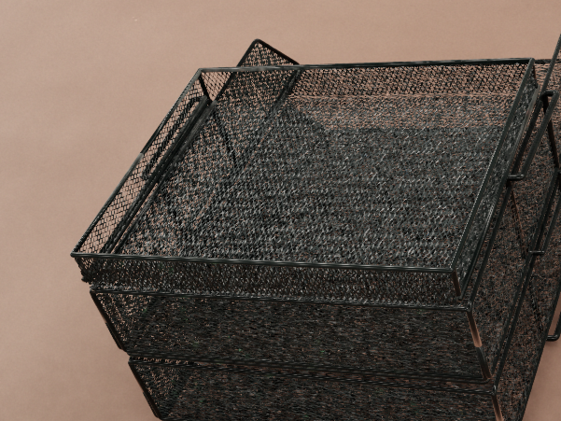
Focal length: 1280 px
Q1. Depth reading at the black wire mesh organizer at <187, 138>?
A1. Its depth is about 35.4 inches.

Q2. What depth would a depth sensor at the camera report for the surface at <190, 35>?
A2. About 51.4 inches.

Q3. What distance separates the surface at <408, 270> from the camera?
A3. I'd say 26.8 inches.

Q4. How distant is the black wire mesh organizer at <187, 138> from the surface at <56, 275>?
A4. Best guess: 8.3 inches.

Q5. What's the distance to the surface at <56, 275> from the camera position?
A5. Looks like 41.1 inches.

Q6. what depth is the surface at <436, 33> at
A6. Estimated at 46.2 inches.

